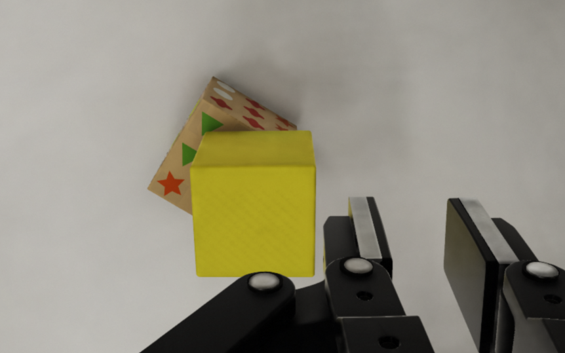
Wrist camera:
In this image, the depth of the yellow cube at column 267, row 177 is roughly 24.7 centimetres.
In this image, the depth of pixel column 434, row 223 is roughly 36.7 centimetres.
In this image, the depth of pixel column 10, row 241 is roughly 37.3 centimetres.
